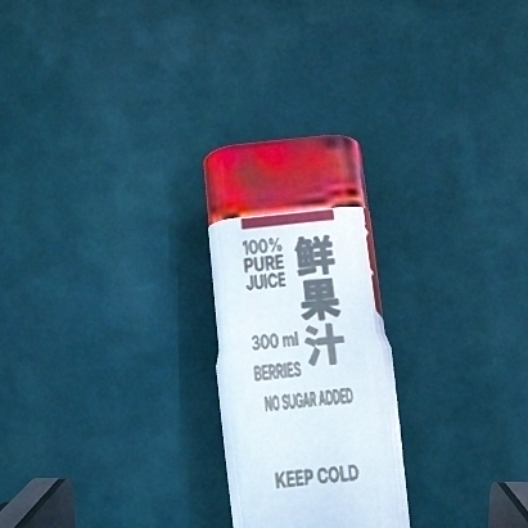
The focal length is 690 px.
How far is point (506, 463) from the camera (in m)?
0.272
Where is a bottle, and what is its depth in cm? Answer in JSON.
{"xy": [315, 292], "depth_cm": 22.6}
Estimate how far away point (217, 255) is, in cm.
23.2
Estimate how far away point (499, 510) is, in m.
0.134
